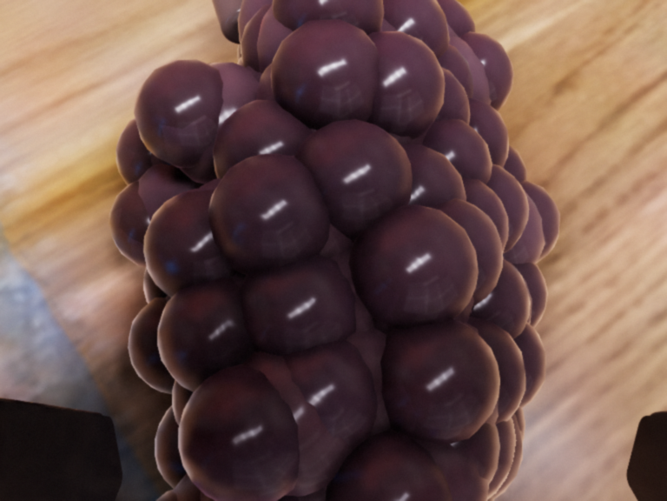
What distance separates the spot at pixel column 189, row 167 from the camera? 11.3 centimetres
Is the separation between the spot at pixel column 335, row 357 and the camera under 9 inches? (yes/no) Yes
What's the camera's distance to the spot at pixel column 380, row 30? 11.0 centimetres
